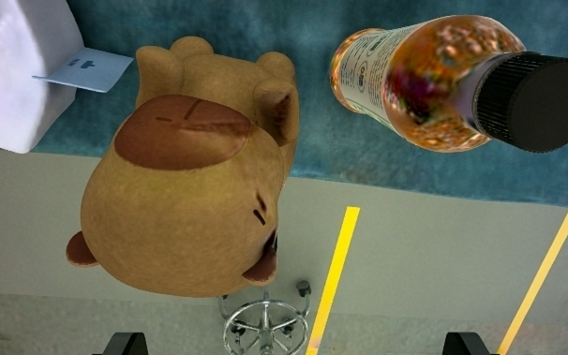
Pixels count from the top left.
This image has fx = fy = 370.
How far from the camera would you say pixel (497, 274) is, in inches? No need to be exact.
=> I'd say 54 in.
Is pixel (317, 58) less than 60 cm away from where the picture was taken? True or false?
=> true
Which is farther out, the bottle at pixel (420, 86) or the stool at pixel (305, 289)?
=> The more distant is the stool.
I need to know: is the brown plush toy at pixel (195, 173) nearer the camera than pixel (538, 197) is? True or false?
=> true
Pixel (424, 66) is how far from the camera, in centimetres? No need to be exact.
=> The depth is 15 cm.
